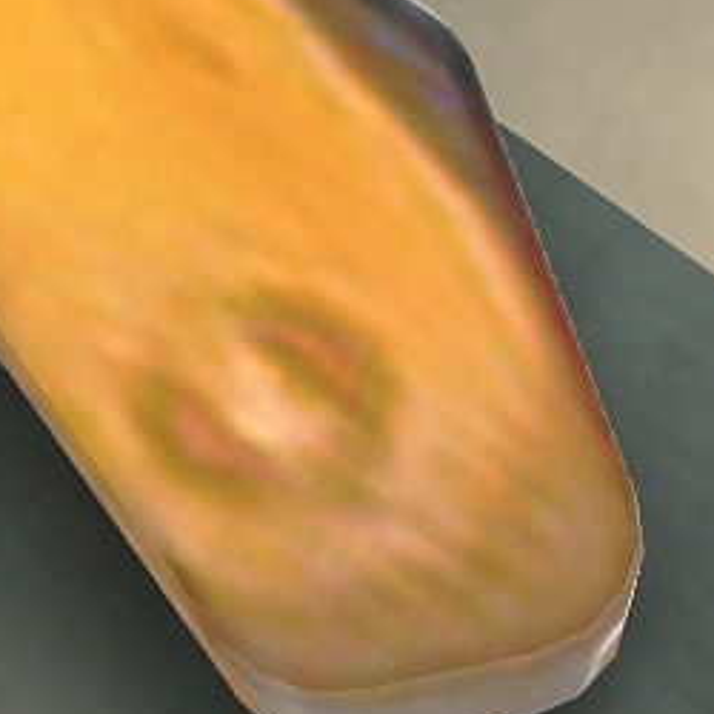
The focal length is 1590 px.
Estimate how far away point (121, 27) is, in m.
0.182
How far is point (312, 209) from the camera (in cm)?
17.4
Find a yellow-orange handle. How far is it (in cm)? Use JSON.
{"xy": [389, 475], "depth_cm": 16.1}
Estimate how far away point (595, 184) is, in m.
1.218
